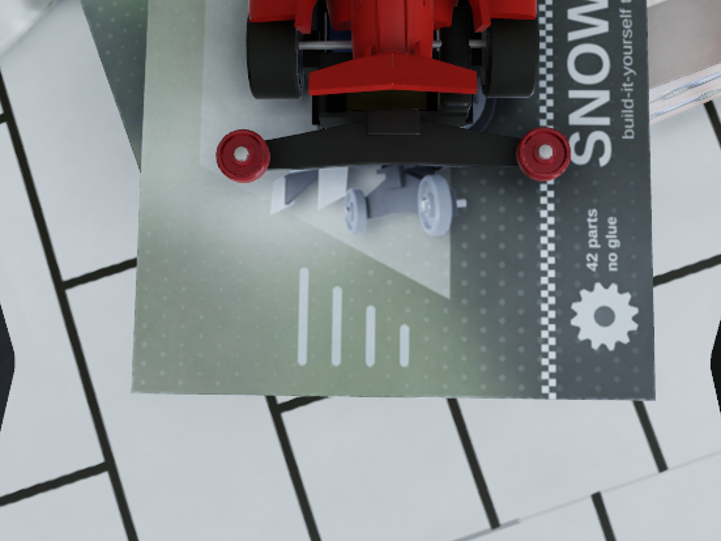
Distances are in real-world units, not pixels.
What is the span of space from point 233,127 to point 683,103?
0.192 m

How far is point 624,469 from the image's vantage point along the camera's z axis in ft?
1.213

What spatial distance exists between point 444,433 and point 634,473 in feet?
0.248

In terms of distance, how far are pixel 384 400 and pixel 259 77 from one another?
0.567 feet

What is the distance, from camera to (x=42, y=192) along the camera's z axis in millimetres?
387

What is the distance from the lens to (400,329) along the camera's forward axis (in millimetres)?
250

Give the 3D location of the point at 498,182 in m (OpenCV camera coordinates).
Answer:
(0.037, -0.024, 0.254)

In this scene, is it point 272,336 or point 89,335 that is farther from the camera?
point 89,335

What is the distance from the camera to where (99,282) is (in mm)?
382

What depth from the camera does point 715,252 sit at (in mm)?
378

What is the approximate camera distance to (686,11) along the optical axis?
30.0 cm

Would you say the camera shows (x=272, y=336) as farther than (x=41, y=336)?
No

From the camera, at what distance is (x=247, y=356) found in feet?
0.822

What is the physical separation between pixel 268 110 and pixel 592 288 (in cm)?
10.0

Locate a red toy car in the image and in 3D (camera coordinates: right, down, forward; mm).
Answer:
[384, 140], at (6, -33, 242)

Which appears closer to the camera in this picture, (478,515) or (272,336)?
(272,336)

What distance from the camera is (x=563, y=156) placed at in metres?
0.237

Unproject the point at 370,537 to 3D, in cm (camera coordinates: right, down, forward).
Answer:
(0.4, 10.4, 36.9)
